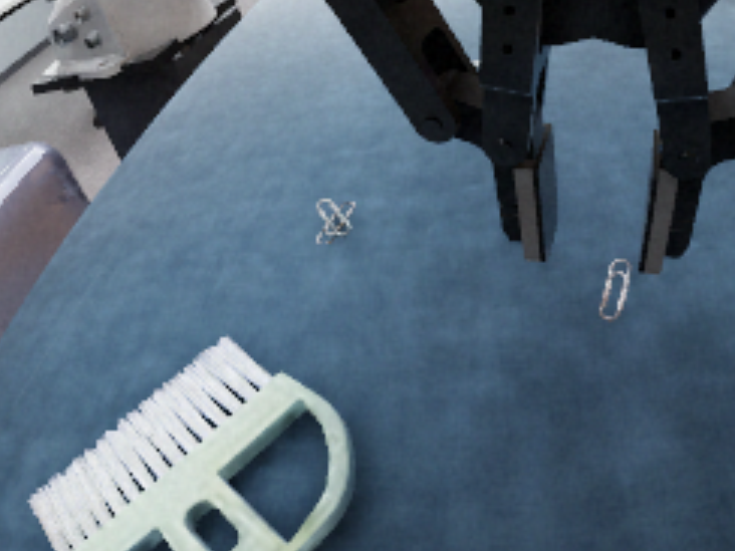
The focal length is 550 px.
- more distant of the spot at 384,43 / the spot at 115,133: the spot at 115,133
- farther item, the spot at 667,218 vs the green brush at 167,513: the green brush at 167,513
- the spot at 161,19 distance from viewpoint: 46.3 centimeters
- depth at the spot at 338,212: 23.8 centimeters
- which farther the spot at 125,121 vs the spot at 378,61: the spot at 125,121
